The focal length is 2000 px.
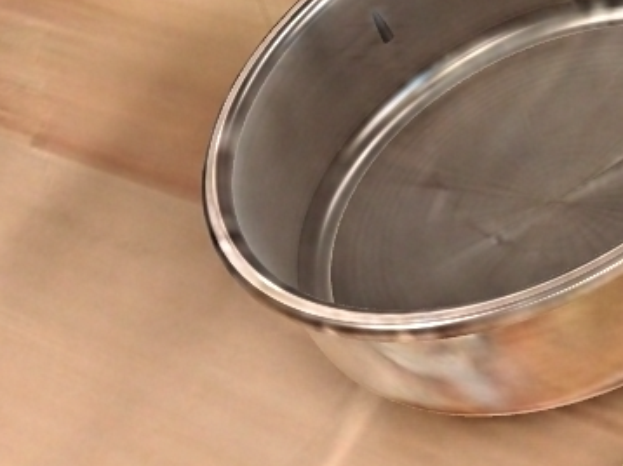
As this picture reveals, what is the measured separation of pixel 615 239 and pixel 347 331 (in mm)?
52

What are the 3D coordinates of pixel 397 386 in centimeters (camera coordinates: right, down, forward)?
(1.3, 2.3, 29.2)

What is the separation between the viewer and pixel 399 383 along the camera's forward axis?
0.291 meters

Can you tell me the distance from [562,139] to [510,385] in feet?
0.193

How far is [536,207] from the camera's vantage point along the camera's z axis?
317 mm

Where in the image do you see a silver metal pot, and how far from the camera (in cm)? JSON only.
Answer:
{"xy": [395, 206], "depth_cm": 33.2}

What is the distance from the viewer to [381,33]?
0.340 m

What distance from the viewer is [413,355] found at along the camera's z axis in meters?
0.282

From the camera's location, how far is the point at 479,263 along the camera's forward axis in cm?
31.4

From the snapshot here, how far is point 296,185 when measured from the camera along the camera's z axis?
0.333m

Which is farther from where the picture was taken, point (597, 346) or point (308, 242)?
point (308, 242)

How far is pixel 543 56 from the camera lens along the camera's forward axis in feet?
1.120

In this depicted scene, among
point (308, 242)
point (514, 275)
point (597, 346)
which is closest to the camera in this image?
point (597, 346)

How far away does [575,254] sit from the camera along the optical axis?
1.004ft

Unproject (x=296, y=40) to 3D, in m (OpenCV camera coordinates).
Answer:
(-0.002, -0.032, 0.331)

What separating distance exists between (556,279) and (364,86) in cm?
8.8

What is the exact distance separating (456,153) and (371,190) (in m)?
0.016

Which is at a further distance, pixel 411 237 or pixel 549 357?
pixel 411 237
